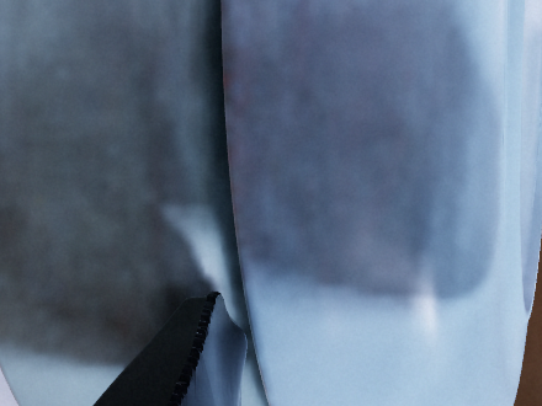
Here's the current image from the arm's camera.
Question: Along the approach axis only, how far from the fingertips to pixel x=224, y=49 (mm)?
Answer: About 7 millimetres.

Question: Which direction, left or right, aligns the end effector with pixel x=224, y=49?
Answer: Left, judging by the image.

